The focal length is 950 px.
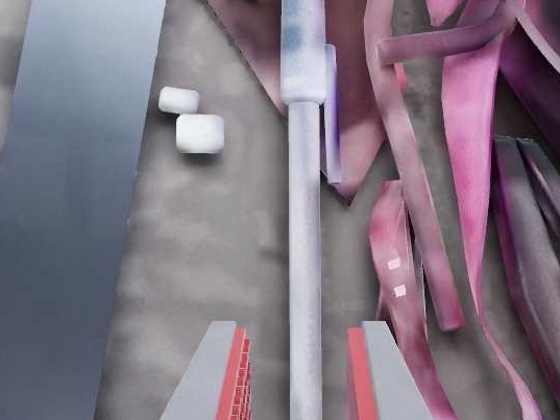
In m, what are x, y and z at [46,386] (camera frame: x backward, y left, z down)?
(-0.207, 0.050, 0.038)

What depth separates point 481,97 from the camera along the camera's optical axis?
0.704 feet

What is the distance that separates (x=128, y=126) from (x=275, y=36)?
0.042 m

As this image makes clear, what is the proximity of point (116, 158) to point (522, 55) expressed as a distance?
9.7 cm

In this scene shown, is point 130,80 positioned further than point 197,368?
Yes

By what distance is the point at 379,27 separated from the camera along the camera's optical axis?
0.714 feet

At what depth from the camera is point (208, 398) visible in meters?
0.153

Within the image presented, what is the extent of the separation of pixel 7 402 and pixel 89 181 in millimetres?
51

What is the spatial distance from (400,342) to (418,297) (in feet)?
0.053

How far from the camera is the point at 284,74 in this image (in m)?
0.216

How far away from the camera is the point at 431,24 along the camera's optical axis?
222 mm

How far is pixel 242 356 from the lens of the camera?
17.8 cm

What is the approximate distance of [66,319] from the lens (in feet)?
0.685

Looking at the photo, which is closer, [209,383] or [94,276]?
[209,383]

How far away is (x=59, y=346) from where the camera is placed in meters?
0.208

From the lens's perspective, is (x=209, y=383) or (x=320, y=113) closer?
(x=209, y=383)

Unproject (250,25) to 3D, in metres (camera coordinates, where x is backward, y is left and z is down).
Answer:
(-0.226, 0.007, -0.044)
